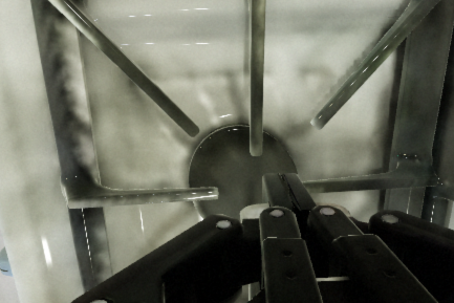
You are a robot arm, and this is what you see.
How far must the jaws travel forward to reach the level of the burner grate at (431, 40)? Tell me briefly. -> Roughly 6.6 cm.
How big is the gap between the gripper tips and point (267, 149)? Tell me briefly. -> Around 7.0 cm to point (267, 149).
where's point (402, 2) from the tool tip, lateral vertical and depth
Answer in a sentence. -> It's 7.7 cm to the right, 8.4 cm up and 7.4 cm forward.
The burner grate at (431, 40) is on the left or the right of the end effector? Answer in a sentence. -> That's right.
If I want the fingers aimed exactly at point (23, 282), how do I shift them without going forward? Answer in a sentence. -> Adjust 16.0 cm to the left and 9.2 cm down.
